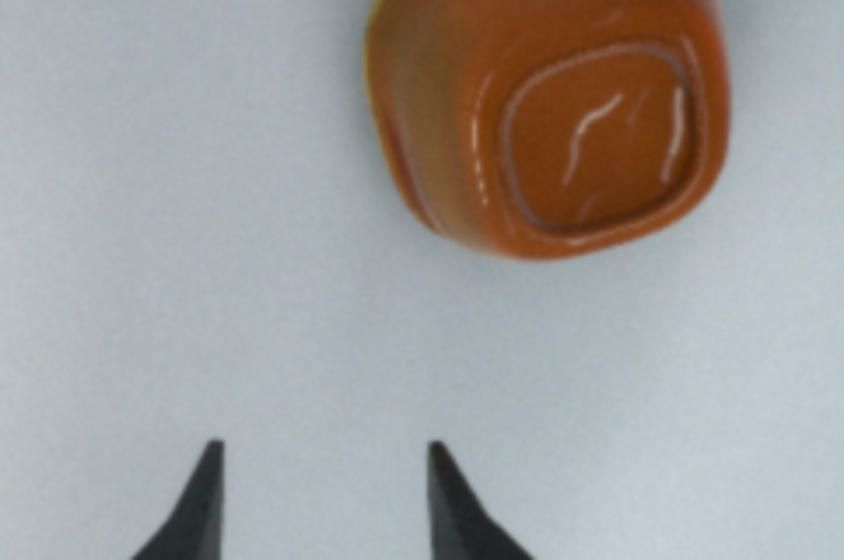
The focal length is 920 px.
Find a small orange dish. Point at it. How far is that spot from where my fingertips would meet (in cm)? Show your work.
Where the fingertips would meet: pixel (327, 501), depth ≈ 18.9 cm
Small orange dish: pixel (506, 148), depth ≈ 22.0 cm
Ahead = object depth − fingertip depth = 22.0 − 18.9 = 3.1 cm
Right of the fingertips ≈ 4.4 cm
Down from the fingertips ≈ -7.3 cm
Straight-line distance = √(ahead² + right² + down²) = √(3.1² + 4.4² + (-7.3)²) = 9.1 cm
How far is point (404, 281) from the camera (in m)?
0.29
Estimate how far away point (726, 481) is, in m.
0.34
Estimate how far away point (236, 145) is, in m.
0.26
